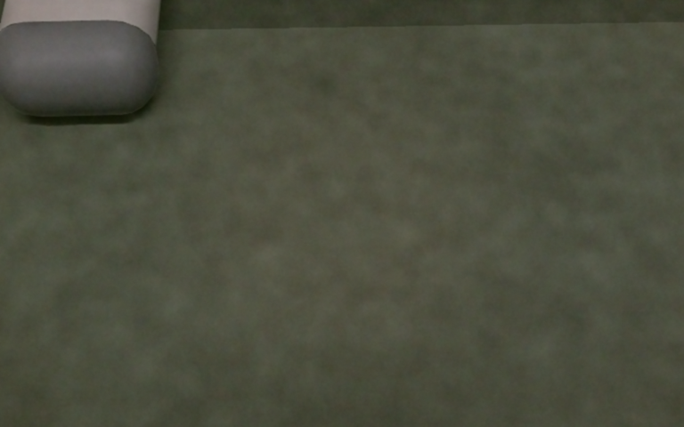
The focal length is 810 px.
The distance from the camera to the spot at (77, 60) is 304 mm.
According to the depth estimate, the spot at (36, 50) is 304 mm from the camera.
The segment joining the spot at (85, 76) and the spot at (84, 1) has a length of 33 mm.
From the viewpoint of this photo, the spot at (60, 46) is 305 mm away.
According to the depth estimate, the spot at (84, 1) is 316 mm from the camera.
